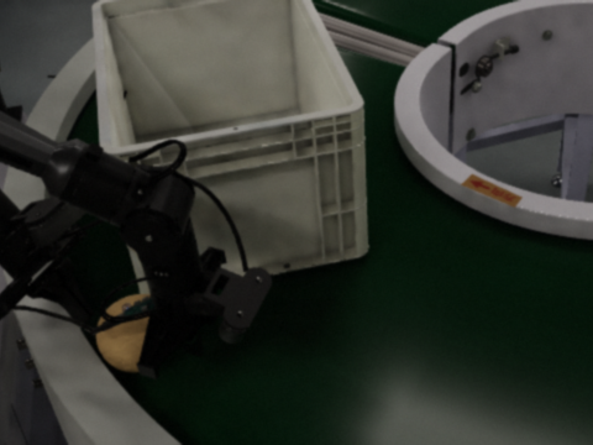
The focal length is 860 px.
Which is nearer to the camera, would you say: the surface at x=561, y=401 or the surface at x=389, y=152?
the surface at x=561, y=401
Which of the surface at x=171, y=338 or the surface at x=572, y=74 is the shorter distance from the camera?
the surface at x=171, y=338
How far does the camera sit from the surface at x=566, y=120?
approx. 7.6 ft
